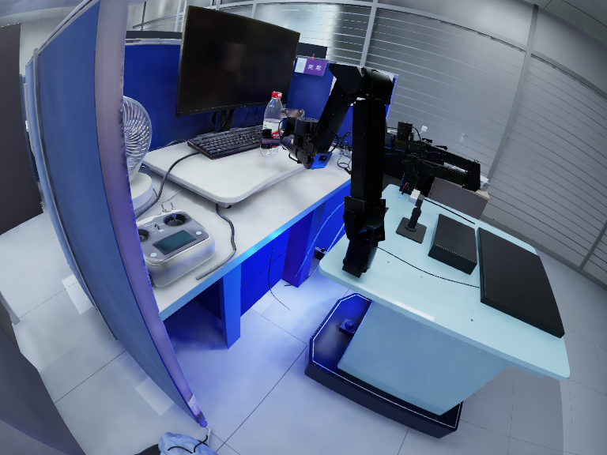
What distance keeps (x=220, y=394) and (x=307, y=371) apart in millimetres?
369

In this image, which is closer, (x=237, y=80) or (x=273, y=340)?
(x=237, y=80)

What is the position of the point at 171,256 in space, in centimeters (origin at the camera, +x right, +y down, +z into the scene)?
(-23.0, 5.0, 42.9)

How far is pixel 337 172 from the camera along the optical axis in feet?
3.466

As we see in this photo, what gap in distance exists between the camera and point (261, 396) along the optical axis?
92.9 cm

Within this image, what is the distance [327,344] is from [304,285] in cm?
50.7

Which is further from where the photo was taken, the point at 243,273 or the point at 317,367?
the point at 243,273

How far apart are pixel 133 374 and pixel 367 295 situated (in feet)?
3.371

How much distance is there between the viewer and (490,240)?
773mm

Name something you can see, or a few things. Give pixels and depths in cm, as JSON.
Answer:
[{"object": "black computer monitor", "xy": [209, 75], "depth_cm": 74.5}, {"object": "black keyboard", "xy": [246, 139], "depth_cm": 96.3}]

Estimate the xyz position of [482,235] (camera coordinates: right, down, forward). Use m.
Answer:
(0.624, 0.029, 0.792)

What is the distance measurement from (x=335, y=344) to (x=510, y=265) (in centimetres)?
74.4

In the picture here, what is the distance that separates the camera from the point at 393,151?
1.965 meters

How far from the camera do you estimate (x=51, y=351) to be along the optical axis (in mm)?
770

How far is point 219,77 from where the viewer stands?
2.582ft

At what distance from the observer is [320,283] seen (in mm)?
1558

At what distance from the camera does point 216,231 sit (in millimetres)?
604
